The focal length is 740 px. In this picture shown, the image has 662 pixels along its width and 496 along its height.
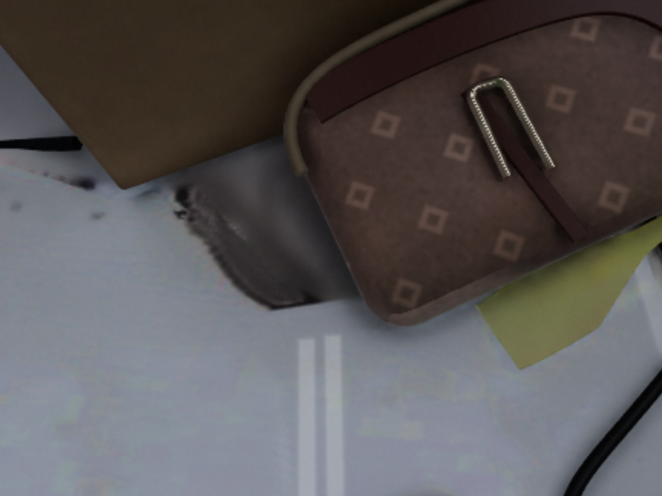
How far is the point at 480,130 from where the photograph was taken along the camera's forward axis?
326 mm

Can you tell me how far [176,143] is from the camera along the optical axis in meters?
0.385

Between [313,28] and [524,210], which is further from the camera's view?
[313,28]

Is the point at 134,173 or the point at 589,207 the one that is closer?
the point at 589,207

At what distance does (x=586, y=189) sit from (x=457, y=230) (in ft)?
0.185

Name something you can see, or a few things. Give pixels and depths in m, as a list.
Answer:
- brown patterned purse [638, 130]: 0.317 m

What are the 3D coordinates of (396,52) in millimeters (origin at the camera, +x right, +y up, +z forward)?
(29, 88, 334)

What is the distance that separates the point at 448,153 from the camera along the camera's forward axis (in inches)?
12.84

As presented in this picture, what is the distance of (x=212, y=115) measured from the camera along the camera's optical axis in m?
0.374

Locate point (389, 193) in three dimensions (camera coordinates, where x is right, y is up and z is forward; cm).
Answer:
(2.6, 2.4, 32.7)

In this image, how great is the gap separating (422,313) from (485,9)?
13.8cm

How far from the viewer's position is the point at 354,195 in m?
0.329

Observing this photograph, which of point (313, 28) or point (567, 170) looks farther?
point (313, 28)

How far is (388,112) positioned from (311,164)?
0.042 meters

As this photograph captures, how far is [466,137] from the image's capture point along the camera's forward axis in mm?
326

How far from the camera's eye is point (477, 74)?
0.330 metres

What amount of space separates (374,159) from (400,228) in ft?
0.109

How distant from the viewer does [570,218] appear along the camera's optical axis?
1.026 feet
